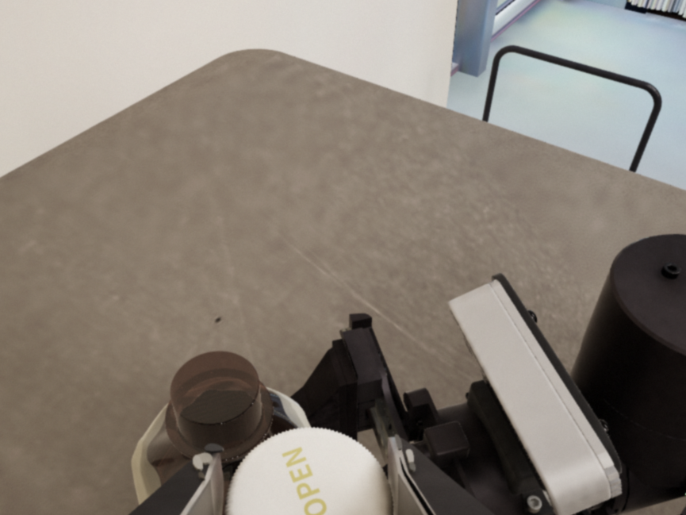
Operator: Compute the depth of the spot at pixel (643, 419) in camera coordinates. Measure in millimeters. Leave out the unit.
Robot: 221
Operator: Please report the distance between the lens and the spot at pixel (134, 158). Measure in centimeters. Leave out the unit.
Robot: 60
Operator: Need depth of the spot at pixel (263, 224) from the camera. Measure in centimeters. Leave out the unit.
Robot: 54
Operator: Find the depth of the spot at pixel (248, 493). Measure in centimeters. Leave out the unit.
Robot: 11
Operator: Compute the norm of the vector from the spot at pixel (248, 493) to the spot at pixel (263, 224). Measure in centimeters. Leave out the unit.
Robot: 44
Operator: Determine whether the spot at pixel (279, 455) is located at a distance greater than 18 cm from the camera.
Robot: no
